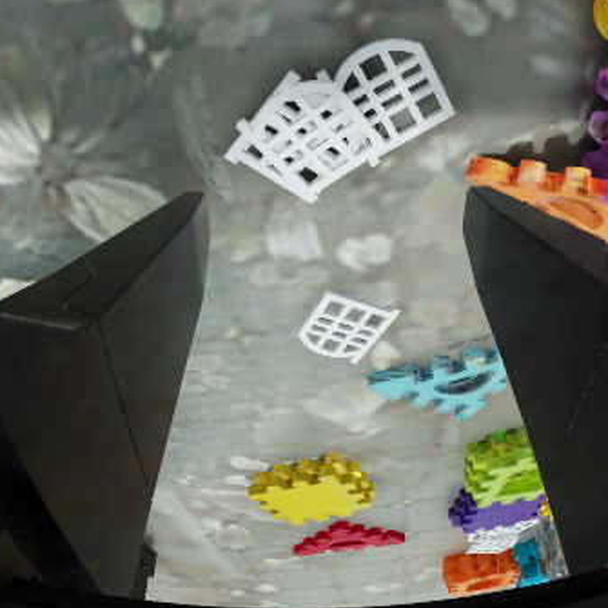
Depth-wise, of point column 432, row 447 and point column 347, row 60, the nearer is point column 347, row 60.
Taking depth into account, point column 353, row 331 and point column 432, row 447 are 10.7 centimetres apart.
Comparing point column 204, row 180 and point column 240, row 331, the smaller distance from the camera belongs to point column 204, row 180.
